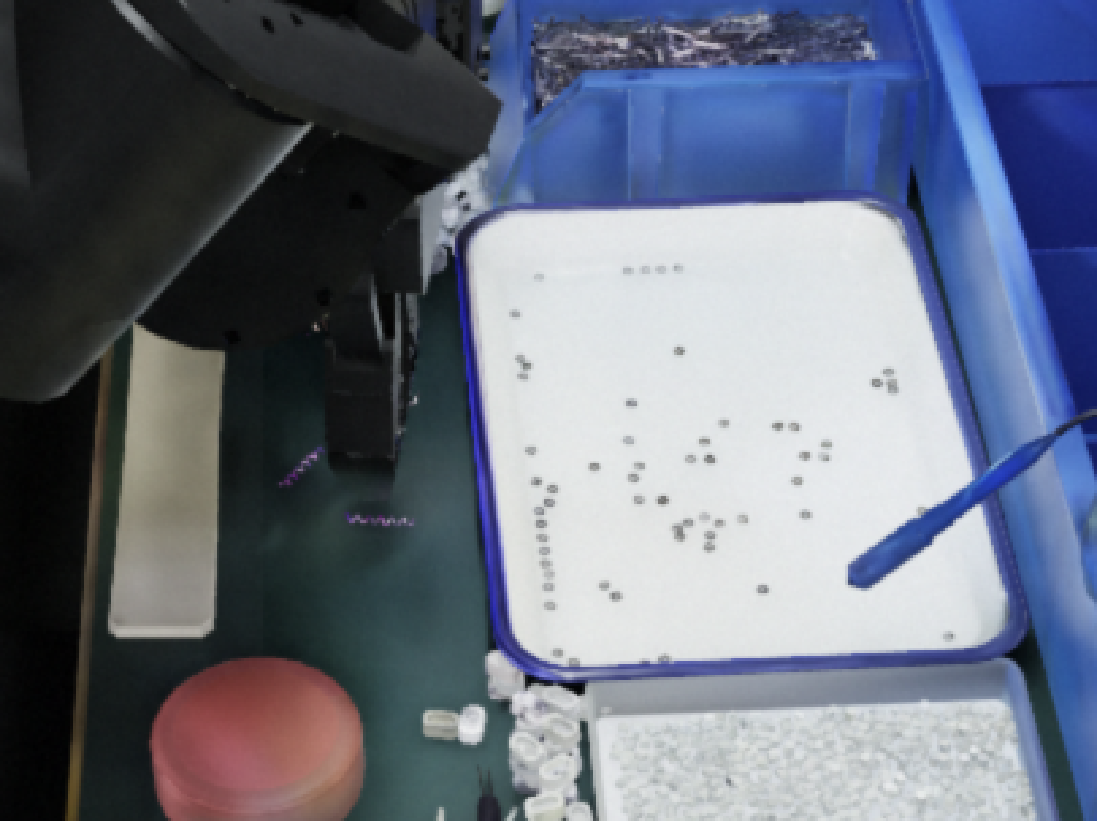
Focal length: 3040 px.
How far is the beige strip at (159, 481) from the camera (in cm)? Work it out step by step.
True span ≈ 4.1 cm
Opposite edges: (122, 479), (218, 485)
Apparent span = √((218 − 122)² + (485 − 479)²) = 96 px
Distance = focal length × true span / apparent span = 3040 × 4.1 / 96 = 129.8 cm
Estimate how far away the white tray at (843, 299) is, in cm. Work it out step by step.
True span ≈ 20.8 cm
Opposite edges: (474, 446), (976, 422)
Apparent span = √((976 − 474)² + (446 − 422)²) = 503 px
Distance = focal length × true span / apparent span = 3040 × 20.8 / 503 = 125.7 cm
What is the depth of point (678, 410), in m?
1.302
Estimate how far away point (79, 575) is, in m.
2.325
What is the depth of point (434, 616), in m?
1.217
